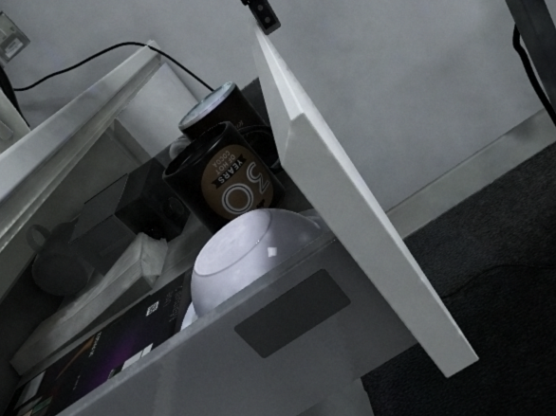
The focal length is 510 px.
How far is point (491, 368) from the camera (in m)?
1.07
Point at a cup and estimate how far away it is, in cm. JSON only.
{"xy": [56, 257], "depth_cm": 69.3}
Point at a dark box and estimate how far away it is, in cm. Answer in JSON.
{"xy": [96, 222], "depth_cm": 63.6}
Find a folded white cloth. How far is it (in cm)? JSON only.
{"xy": [46, 342], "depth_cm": 58.6}
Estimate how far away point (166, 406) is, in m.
0.29
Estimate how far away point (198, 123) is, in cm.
56.8
